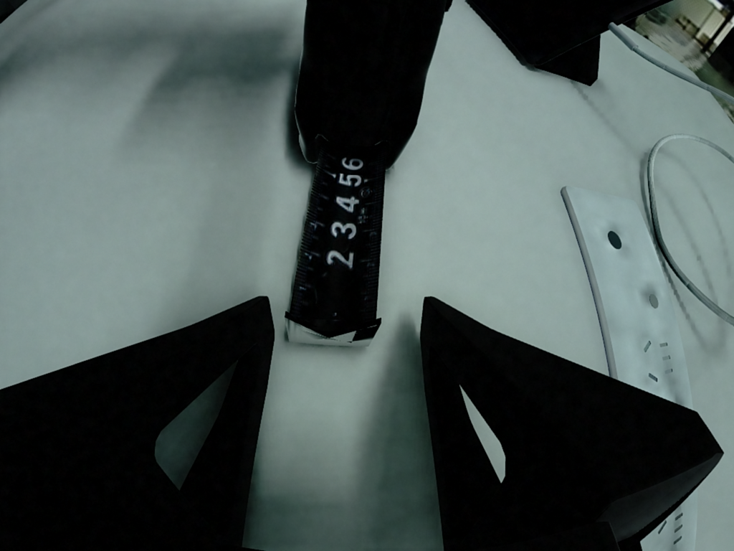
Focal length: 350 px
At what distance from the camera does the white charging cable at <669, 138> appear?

176 mm

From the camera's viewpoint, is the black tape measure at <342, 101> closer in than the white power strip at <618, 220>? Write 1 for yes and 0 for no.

1

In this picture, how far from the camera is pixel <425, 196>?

132 mm

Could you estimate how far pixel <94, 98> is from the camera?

133 mm

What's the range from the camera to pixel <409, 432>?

96 mm

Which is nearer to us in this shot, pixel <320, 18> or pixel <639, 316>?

pixel <320, 18>

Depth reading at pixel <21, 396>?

26 mm

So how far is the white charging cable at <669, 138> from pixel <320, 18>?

256 mm

